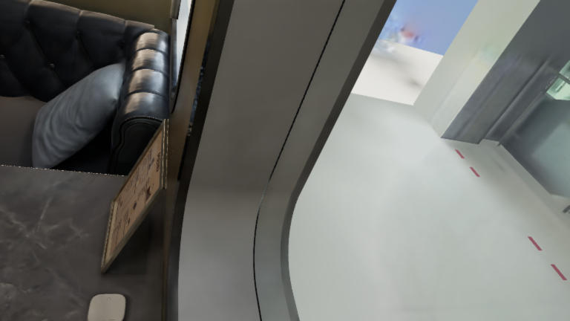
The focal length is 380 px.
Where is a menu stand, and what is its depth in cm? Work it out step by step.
Location: (119, 247)
Edge pixels: (119, 274), (154, 134)
Apparent size = sqrt((154 - 119)^2 + (274 - 134)^2) = 144 px
True size ≈ 32.5 cm
Distance = focal length * true size / apparent size = 380 * 32.5 / 144 = 85.8 cm
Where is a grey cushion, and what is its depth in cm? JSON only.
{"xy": [87, 117], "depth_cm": 128.7}
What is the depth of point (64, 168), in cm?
139.7
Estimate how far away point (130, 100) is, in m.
1.234
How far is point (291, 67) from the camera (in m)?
0.618
